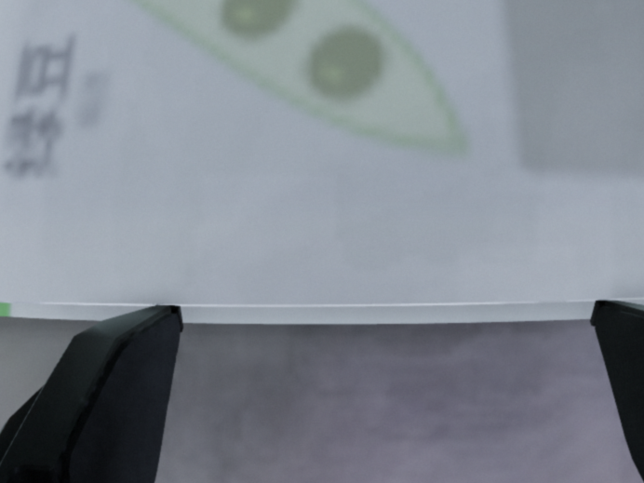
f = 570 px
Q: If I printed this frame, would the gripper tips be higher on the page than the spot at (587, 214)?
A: No.
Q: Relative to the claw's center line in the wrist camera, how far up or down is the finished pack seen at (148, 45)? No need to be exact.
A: Should be 2 inches up.
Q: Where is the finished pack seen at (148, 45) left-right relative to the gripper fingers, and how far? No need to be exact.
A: Around 2 inches left.
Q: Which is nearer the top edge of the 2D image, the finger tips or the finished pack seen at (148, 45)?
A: The finished pack seen at (148, 45) is nearer the top of the 2D image than the finger tips.
